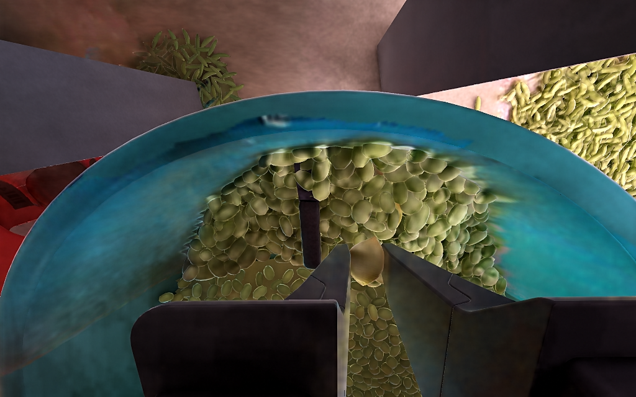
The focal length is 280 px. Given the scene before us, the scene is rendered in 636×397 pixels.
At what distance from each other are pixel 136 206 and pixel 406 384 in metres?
0.301

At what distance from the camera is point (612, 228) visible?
0.410 ft

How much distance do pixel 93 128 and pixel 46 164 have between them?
9.5cm

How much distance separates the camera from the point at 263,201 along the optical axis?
0.692ft

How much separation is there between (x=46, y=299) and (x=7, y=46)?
331 millimetres

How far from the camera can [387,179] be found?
174mm

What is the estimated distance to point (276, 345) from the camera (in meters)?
0.039

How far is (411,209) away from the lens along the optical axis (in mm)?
172

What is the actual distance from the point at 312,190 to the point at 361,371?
218mm

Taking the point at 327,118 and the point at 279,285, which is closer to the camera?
the point at 327,118

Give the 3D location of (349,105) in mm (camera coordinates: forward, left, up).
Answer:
(113, -13, 38)

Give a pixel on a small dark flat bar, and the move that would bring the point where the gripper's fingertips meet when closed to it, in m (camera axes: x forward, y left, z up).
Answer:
(307, 216), offset (0.075, 0.024, 0.011)

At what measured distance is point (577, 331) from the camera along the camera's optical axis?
37 millimetres

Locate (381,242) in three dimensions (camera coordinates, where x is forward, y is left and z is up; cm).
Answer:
(20.7, -4.7, -3.2)

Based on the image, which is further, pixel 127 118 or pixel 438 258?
pixel 127 118

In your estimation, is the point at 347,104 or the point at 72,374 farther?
the point at 72,374

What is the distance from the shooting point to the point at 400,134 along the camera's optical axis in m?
0.119

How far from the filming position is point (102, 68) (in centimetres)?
43.8
